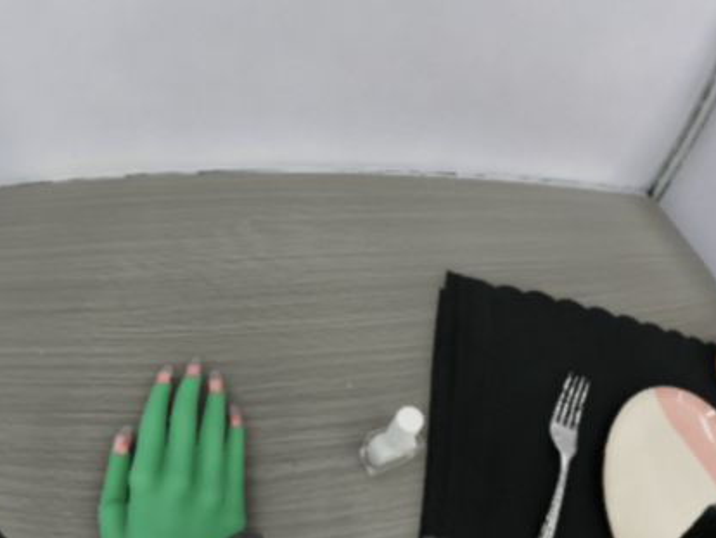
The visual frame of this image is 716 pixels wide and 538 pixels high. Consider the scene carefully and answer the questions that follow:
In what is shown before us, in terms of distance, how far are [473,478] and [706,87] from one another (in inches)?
27.52

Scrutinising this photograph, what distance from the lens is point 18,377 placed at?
259mm

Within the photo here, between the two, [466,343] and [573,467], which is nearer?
[573,467]

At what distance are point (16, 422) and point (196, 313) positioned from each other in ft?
0.549

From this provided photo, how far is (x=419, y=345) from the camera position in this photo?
1.153 ft

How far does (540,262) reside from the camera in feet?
1.485

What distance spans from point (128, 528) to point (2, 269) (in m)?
0.284

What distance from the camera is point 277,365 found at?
31.6 centimetres

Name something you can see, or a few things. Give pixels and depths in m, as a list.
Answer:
- silver fork (561, 440): 0.296 m
- clear nail polish bottle (369, 452): 0.261 m
- white nail polish cap (402, 422): 0.234 m

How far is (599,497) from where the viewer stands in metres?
0.272

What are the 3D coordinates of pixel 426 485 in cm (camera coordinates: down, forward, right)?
(14.3, 26.9, 4.6)

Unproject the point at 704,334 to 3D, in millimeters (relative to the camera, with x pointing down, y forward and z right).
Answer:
(78, 425, 426)

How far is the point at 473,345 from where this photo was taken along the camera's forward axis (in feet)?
1.151

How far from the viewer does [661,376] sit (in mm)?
364

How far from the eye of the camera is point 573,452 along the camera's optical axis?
0.941 ft

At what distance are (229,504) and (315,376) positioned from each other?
11.7 centimetres

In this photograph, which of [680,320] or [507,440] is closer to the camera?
[507,440]

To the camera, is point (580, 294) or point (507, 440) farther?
point (580, 294)
